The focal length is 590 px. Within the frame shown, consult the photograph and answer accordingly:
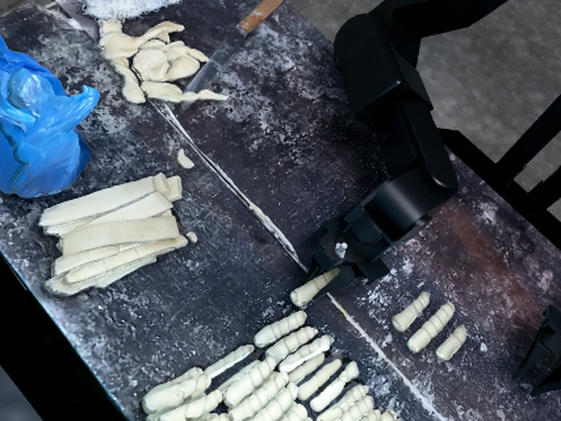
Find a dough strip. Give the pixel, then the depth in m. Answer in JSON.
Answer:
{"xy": [62, 215], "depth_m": 0.871}

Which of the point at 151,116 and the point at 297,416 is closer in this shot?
the point at 297,416

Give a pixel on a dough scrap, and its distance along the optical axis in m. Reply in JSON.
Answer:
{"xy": [180, 69], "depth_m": 1.034}

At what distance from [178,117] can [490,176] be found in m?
0.715

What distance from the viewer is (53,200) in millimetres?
906

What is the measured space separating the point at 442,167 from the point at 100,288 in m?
0.508

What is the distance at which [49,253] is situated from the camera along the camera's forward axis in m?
0.867

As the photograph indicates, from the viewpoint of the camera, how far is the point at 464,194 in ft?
3.379

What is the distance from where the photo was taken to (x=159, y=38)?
1.072 meters

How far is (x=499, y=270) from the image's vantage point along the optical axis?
973 mm

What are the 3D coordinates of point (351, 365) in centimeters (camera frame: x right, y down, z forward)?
(10.2, 22.1, 84.9)

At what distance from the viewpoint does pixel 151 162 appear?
962mm

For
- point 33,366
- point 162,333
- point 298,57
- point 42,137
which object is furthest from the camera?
point 33,366

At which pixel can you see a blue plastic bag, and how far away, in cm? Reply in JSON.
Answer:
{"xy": [12, 121], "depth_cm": 76.2}

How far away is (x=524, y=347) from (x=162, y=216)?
0.595m

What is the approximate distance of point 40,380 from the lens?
5.024 ft

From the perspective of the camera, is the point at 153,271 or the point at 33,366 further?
the point at 33,366

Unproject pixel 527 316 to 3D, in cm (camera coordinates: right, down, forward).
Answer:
(39.0, 16.7, 94.3)

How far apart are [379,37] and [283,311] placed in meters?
0.423

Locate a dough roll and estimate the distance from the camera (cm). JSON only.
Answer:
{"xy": [335, 388], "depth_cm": 82.9}

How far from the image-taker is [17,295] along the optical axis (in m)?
1.620
